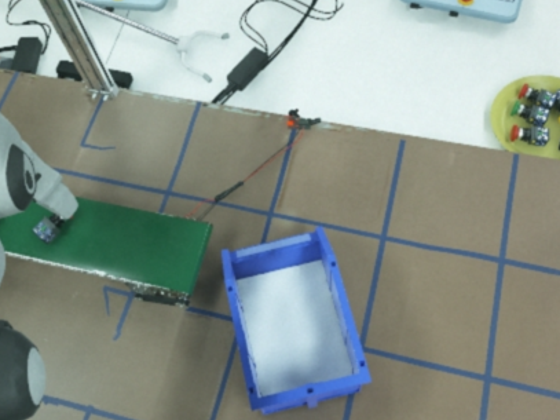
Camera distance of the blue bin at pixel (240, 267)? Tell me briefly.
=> Looks like 1.29 metres.
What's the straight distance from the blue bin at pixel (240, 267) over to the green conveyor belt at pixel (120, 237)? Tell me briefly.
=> Estimated: 0.26 metres.
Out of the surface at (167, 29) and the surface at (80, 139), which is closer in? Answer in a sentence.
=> That would be the surface at (80, 139).
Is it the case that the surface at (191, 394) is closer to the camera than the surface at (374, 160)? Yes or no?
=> Yes
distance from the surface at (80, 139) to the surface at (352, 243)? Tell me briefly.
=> approx 0.68 metres
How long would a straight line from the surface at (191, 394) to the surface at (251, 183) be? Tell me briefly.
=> Just about 0.47 metres.
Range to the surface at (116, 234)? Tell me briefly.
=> Roughly 1.32 metres.
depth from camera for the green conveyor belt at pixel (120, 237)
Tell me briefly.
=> 1.32 metres, roughly.
